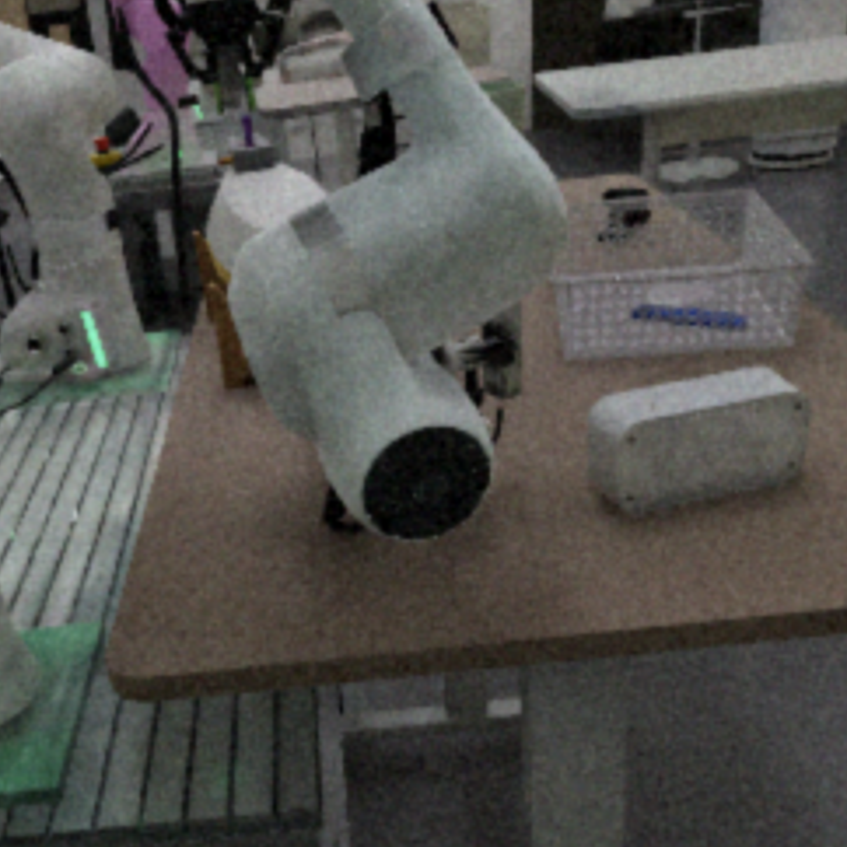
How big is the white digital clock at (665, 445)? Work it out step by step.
Real size ≈ 14.3 cm
Edges: (588, 461), (807, 417)
Apparent size = sqrt((807 - 588)^2 + (461 - 417)^2) = 223 px
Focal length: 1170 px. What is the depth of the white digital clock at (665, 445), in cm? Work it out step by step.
Depth = focal length * real size / apparent size = 1170 * 14.3 / 223 = 75.0 cm
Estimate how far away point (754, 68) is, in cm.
238.4
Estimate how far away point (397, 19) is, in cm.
55.7
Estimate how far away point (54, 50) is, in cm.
146.3
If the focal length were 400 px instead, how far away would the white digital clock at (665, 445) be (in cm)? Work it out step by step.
Depth = focal length * real size / apparent size = 400 * 14.3 / 223 = 25.7 cm
